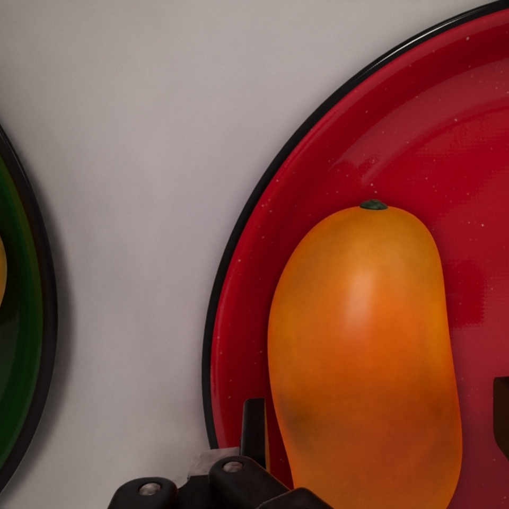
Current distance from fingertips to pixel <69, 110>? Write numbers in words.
fourteen centimetres
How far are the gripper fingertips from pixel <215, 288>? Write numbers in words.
six centimetres
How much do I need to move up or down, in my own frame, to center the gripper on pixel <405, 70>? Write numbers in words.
up: ten centimetres
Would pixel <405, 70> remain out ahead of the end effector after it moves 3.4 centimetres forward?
no
